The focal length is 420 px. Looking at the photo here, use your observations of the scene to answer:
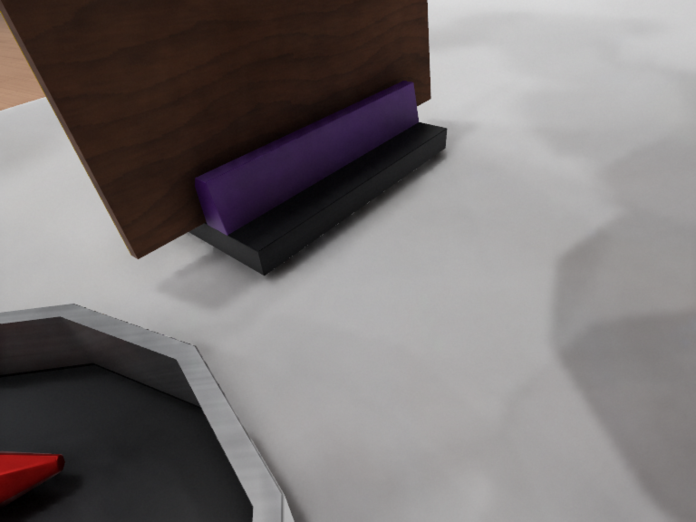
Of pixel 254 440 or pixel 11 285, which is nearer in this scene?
pixel 254 440

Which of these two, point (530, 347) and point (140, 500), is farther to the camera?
point (530, 347)

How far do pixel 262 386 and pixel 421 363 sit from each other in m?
0.029

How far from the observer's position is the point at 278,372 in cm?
7.7

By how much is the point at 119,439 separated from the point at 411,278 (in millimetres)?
63

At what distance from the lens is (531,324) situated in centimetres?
8.2

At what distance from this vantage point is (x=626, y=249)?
9.8 cm

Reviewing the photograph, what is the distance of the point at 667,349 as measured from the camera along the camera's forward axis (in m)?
0.075

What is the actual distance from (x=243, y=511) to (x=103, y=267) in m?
0.078

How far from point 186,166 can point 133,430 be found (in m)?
0.057

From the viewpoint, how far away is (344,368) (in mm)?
76

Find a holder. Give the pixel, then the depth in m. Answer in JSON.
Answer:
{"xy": [245, 225], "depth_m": 0.101}

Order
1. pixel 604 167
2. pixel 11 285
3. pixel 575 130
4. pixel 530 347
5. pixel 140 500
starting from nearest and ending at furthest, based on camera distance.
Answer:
pixel 140 500, pixel 530 347, pixel 11 285, pixel 604 167, pixel 575 130

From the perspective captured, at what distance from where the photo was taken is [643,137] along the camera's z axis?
0.145 metres

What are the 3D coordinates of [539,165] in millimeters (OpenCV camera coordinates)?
(62, -31, 133)

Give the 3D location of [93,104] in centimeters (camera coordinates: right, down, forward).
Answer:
(-4.7, -2.9, 7.7)

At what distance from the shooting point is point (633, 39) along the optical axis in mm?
252

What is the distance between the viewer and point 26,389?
0.223ft
